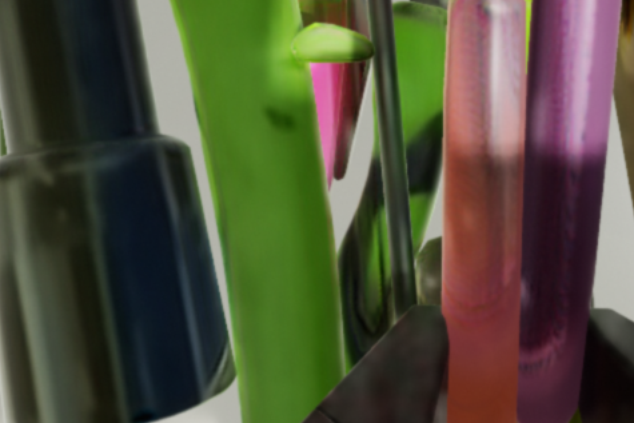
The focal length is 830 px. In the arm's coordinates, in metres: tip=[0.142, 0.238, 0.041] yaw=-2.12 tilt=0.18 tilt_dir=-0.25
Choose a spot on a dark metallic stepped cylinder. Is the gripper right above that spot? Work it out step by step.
Dark metallic stepped cylinder: at (104, 179)
Where the gripper would land: (487, 293)
Gap right in the picture ~ -0.052 m
Gap up in the picture ~ 0.021 m
Picture right, in the arm's axes = (cos(yaw), sin(yaw)) = (cos(-2.12), sin(-2.12)) = (-0.522, -0.853)
Picture up, in the arm's axes = (-sin(yaw), cos(yaw)) = (0.853, -0.522)
Move = gap right * picture right + gap up * picture up = -0.052 * (-0.522, -0.853) + 0.021 * (0.853, -0.522) = (0.045, 0.033) m
Goal = tip + move = (0.142, 0.238) + (0.045, 0.033) = (0.187, 0.271) m
Length of the move = sqrt(0.045**2 + 0.033**2) = 0.056 m
Lined up (within 0.02 m)? 0.056 >= 0.02, so no
